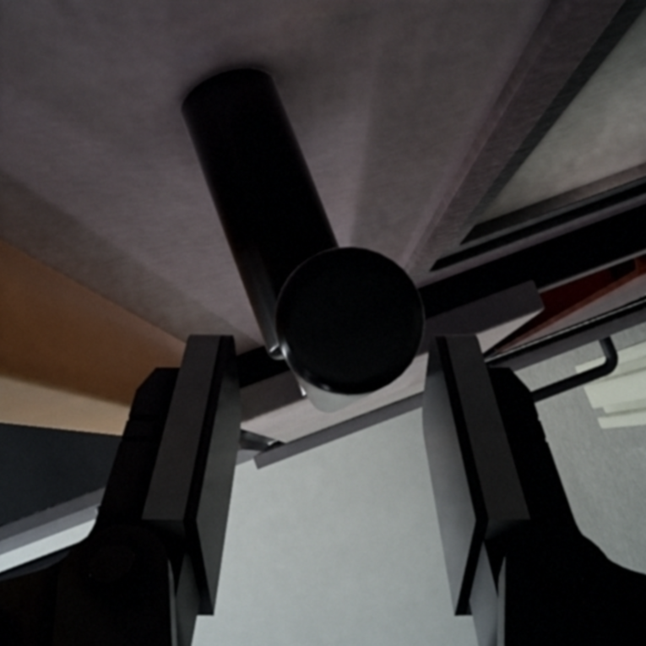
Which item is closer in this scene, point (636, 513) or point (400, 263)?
point (400, 263)

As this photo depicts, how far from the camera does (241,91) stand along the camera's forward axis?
0.268 feet

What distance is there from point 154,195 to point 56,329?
0.037 meters

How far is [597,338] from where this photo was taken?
0.698 meters

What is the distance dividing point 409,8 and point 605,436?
4.836 feet

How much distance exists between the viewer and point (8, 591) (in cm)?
8.3

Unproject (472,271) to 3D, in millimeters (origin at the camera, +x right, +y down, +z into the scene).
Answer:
(71, -24, 342)

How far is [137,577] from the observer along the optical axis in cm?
7.9

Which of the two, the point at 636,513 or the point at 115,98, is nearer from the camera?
the point at 115,98

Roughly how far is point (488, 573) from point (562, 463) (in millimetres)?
1790

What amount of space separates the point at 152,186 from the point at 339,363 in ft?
0.169

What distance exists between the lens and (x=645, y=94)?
182 mm

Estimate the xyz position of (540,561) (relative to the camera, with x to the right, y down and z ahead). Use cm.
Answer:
(2.4, 2.6, 7.9)

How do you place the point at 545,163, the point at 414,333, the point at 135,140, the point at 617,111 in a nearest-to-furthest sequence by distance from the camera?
the point at 414,333, the point at 135,140, the point at 617,111, the point at 545,163

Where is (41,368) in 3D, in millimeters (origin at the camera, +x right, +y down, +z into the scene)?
(-46, 7, 118)

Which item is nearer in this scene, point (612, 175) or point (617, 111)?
point (617, 111)

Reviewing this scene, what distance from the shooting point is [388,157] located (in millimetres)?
135

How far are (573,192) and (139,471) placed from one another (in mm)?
223

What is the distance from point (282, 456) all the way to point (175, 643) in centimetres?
61.4

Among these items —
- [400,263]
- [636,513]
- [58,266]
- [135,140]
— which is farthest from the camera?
[636,513]

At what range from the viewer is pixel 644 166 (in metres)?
0.274

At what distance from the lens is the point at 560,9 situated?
95 mm

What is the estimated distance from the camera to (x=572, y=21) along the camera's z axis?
9.7 centimetres
